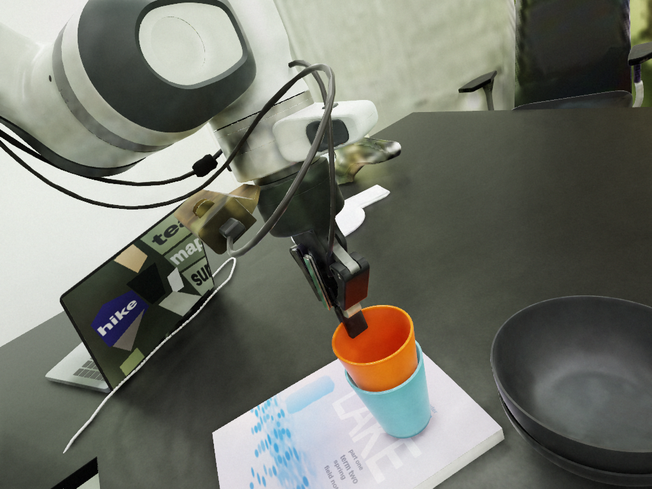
distance camera point (449, 257)
Answer:
716 mm
How much further from the camera does the laptop near (124, 336) appear to be than the blue cup near (412, 396)?
Answer:
321 mm
How much farther away does point (116, 423) sit than point (179, 53)?
Answer:
401 mm
Estimate the distance between the camera and point (210, 232).
Answer:
285 mm
camera to point (482, 138) longer than camera to point (480, 367)?
Answer:
Yes
how about point (1, 416), is it farther than 2000 mm from the camera
Answer:
No
